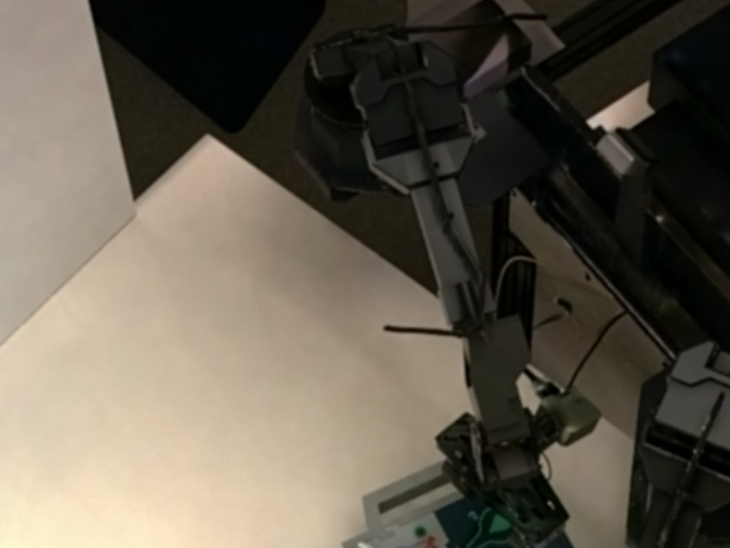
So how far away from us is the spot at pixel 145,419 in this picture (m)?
2.68m
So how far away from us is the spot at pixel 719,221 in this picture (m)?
2.77m
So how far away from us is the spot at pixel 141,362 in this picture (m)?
2.71m
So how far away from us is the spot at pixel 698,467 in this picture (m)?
2.08m
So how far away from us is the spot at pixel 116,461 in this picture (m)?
2.65m
